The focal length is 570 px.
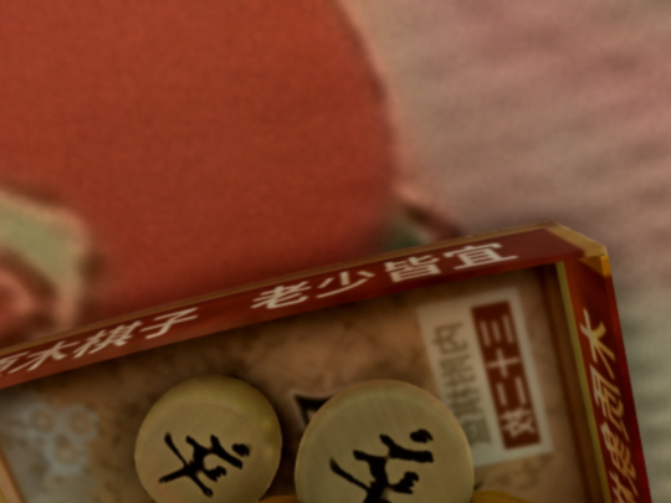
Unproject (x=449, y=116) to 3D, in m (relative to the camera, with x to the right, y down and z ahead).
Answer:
(0.021, -0.024, 0.102)

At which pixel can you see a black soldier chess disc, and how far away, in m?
(210, 446), 0.106 m

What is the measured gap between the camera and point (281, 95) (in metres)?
0.103

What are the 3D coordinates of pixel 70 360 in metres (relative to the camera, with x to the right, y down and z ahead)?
(-0.043, 0.018, 0.097)

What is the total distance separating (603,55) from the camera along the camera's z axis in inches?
3.84

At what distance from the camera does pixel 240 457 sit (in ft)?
0.349

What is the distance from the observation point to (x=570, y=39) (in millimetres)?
97

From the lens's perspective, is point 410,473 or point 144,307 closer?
point 410,473

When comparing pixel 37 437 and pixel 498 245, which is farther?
pixel 37 437

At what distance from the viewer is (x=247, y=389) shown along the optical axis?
4.35 inches

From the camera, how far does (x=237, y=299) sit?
0.103m

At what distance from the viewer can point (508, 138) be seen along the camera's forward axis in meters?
0.102

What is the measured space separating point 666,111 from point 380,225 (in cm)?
5.5

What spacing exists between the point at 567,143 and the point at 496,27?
0.080 ft

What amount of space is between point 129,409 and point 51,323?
23 millimetres

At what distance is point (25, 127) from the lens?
10.7 cm

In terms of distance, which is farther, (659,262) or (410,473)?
(659,262)

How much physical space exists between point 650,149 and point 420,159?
0.042 metres
